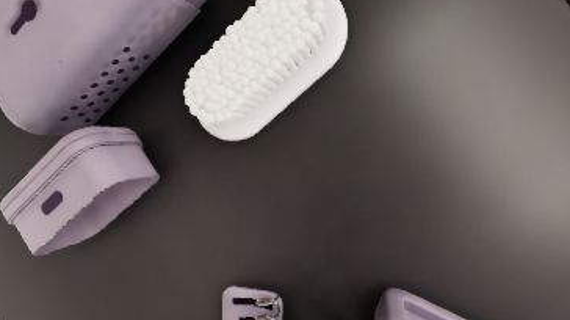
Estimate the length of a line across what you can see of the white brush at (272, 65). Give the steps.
Real size ≈ 4.4 cm
Opposite edges: (232, 25), (301, 94)
Apparent size = √((301 - 232)² + (94 - 25)²) = 98 px
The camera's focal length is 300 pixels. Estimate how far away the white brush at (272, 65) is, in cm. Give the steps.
Depth = focal length · real size / apparent size = 300 · 4.4 / 98 = 13.5 cm
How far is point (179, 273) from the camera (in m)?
0.18
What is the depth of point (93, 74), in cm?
14.4
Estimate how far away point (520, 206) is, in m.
0.13
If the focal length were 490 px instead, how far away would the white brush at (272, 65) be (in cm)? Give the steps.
Depth = focal length · real size / apparent size = 490 · 4.4 / 98 = 22.0 cm
